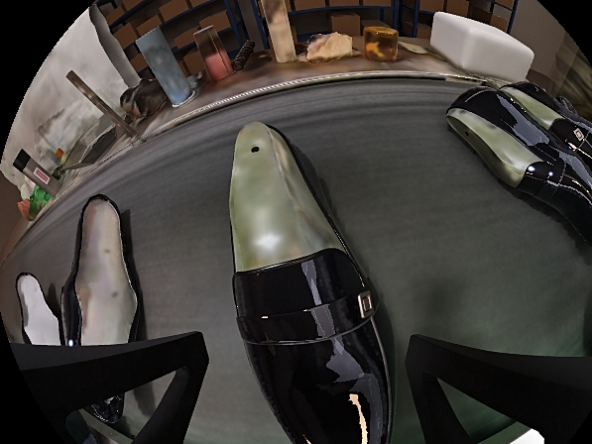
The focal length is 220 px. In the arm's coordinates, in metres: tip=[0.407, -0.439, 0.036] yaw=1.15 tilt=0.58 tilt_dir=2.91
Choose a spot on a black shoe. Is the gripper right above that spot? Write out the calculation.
Black shoe: pixel (309, 328)
Going straight down, the gripper lands at: (316, 348)
Offset right in the picture ≈ -0.002 m
Offset up in the picture ≈ 0.010 m
Picture right, in the arm's axes = (cos(yaw), sin(yaw)) = (cos(1.15), sin(1.15)) = (0.408, 0.913)
Picture up, in the arm's axes = (-sin(yaw), cos(yaw)) = (-0.913, 0.408)
Move = offset right · picture right + offset up · picture up = -0.002 · (0.408, 0.913) + 0.010 · (-0.913, 0.408) = (-0.010, 0.002) m
Target = tip + move = (0.407, -0.439) + (-0.010, 0.002) = (0.397, -0.437) m
Length of the move = √((-0.010)² + 0.002²) = 0.010 m
Lined up (within 0.02 m)? 0.010 < 0.02, so yes
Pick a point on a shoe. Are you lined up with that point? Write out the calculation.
Shoe: pixel (112, 302)
Going straight down, the gripper lands at: (316, 348)
Offset right in the picture ≈ -0.205 m
Offset up in the picture ≈ 0.010 m
Picture right, in the arm's axes = (cos(yaw), sin(yaw)) = (cos(1.15), sin(1.15)) = (0.408, 0.913)
Picture up, in the arm's axes = (-sin(yaw), cos(yaw)) = (-0.913, 0.408)
Move = offset right · picture right + offset up · picture up = -0.205 · (0.408, 0.913) + 0.010 · (-0.913, 0.408) = (-0.093, -0.183) m
Target = tip + move = (0.407, -0.439) + (-0.093, -0.183) = (0.314, -0.622) m
Length of the move = √((-0.093)² + (-0.183)²) = 0.205 m
Lined up (within 0.02 m)? 0.205 ≥ 0.02, so no
